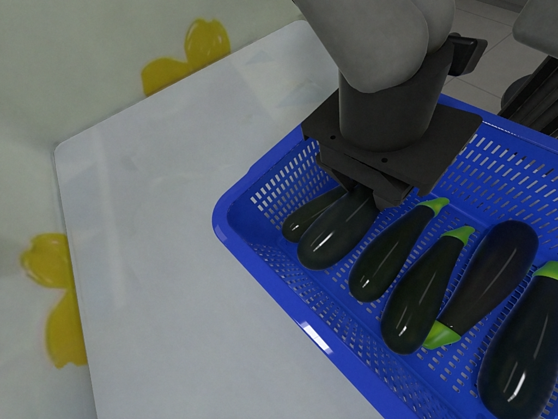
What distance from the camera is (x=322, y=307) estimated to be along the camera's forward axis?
0.21m

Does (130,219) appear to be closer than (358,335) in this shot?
No

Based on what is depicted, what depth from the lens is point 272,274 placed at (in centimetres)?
19.9

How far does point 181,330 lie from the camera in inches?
11.61

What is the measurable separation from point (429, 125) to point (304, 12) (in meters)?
0.11

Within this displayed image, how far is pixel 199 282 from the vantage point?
1.043 feet

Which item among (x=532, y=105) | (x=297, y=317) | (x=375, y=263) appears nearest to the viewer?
(x=297, y=317)

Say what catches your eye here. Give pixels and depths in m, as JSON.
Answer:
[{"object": "eggplant", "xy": [332, 248], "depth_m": 0.207}]

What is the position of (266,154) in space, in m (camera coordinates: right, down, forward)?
(-0.014, -0.060, 0.257)

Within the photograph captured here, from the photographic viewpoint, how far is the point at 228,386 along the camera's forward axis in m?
0.26

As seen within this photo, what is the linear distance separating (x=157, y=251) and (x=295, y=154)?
0.25 m

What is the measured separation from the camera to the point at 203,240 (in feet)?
1.13

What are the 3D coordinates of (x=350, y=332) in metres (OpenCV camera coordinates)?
(0.064, 0.110, 0.210)

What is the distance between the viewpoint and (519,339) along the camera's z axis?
20.9 cm

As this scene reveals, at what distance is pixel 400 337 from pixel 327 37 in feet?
0.81

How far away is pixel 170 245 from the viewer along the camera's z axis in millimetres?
349

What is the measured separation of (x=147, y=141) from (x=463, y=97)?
1.61 metres

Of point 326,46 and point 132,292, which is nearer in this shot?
point 326,46
